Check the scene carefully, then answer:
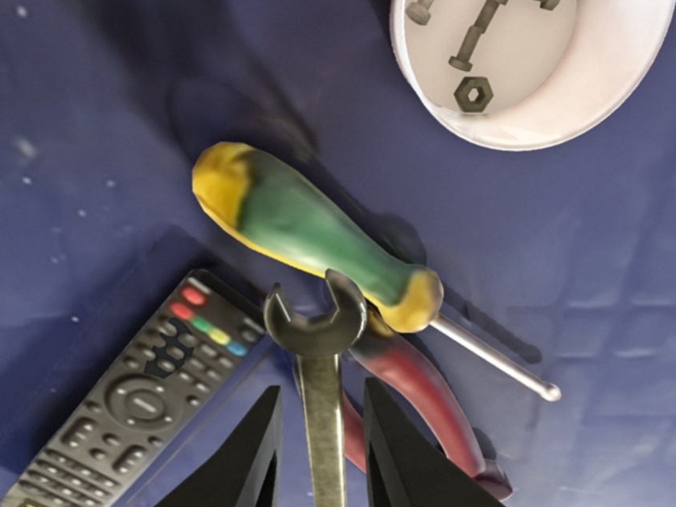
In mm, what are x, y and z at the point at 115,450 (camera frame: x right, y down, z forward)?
(-101, 89, 199)

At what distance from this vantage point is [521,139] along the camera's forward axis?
0.13 metres

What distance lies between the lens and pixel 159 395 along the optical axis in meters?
0.19

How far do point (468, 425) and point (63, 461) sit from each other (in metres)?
0.19

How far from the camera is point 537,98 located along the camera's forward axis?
0.15m

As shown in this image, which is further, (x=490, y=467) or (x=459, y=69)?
(x=490, y=467)

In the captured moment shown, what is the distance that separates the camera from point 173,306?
0.17m

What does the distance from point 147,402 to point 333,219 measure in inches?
4.55

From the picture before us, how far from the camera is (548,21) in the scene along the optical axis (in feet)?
0.47

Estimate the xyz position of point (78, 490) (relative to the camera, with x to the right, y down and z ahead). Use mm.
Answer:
(-124, 113, 209)

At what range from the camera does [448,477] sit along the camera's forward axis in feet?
0.21

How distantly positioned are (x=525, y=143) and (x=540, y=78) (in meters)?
0.04

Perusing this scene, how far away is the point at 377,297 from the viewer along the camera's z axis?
0.17 metres

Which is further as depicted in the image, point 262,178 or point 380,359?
point 380,359

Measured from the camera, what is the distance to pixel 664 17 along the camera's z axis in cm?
10.9

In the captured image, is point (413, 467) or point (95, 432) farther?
point (95, 432)
